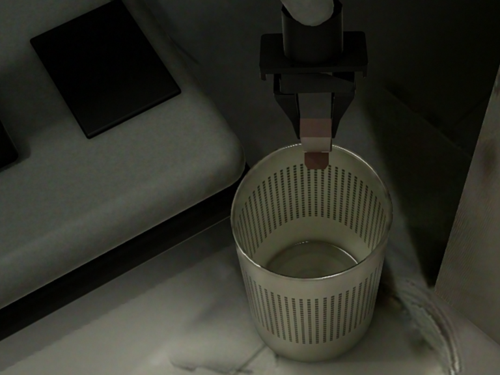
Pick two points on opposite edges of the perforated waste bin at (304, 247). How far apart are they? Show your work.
Actual size ≈ 19.6 cm
Opposite edges: (232, 235), (382, 266)
Size in pixels = √((382 - 232)² + (266 - 235)²) = 153 px
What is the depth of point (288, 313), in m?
1.254
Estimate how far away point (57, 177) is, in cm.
132.7
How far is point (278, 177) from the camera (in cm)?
130.5
